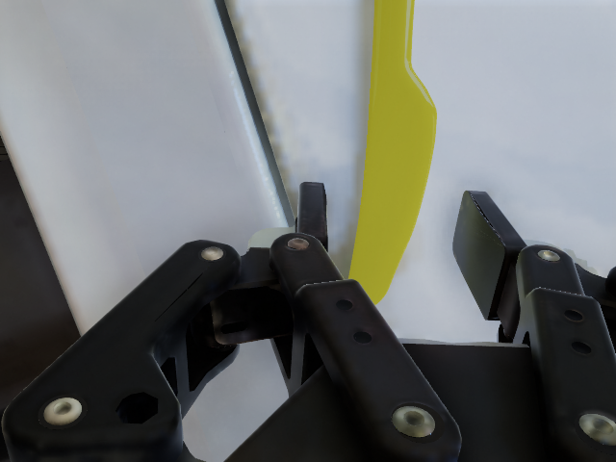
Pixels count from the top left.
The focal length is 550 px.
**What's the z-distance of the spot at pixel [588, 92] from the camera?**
18.2 centimetres.

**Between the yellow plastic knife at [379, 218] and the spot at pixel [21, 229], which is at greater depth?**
The spot at pixel [21, 229].

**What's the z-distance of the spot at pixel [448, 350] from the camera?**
9.8 centimetres.

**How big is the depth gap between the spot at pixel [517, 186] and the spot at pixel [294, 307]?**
8.0 centimetres.

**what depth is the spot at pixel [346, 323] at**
9.2 centimetres.

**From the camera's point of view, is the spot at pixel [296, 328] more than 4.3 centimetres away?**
Yes.

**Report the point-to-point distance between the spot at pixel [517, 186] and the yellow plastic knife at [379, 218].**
4.8 centimetres.

